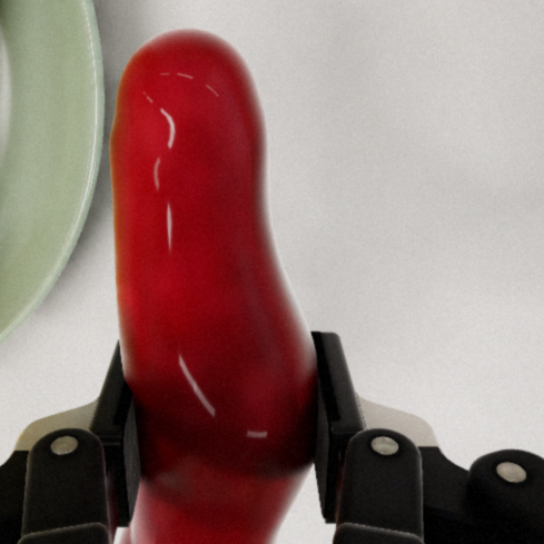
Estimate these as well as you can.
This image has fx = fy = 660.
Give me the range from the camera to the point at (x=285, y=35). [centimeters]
18.7 centimeters or so.

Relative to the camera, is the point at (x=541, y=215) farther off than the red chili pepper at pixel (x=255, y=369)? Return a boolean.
True

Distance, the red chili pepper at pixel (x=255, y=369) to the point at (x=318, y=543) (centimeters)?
approx 17.0 centimeters

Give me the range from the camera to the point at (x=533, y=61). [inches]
I'd estimate 7.6 inches.

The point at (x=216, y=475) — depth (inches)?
I'd estimate 4.8 inches.

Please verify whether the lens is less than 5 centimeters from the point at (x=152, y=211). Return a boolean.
False

